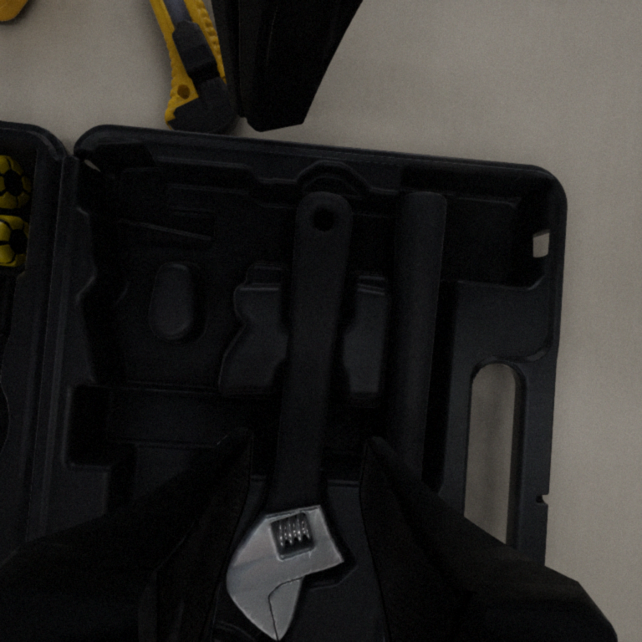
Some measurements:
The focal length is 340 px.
lateral and vertical fingertip move to the adjustable wrench at (263, 569) = 1.9 cm to the left, 6.2 cm down
gripper tip distance to the spot at (614, 48) = 26.3 cm
finger alignment to the spot at (466, 188) = 7.6 cm to the right, 9.6 cm up
end effector tip to the spot at (79, 419) distance = 10.5 cm
the adjustable wrench at (263, 569) forward separation from the fingertips along the tool axis = 1.2 cm
